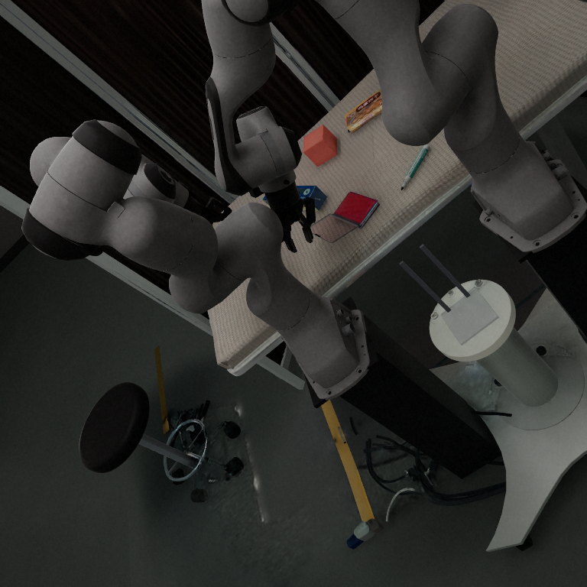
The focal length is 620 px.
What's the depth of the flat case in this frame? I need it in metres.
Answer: About 1.52 meters.
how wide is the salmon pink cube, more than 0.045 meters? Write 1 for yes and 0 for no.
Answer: 1
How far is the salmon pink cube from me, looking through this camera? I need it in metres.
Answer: I'd say 1.72 meters.
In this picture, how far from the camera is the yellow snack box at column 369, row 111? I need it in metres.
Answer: Roughly 1.71 meters from the viewpoint.
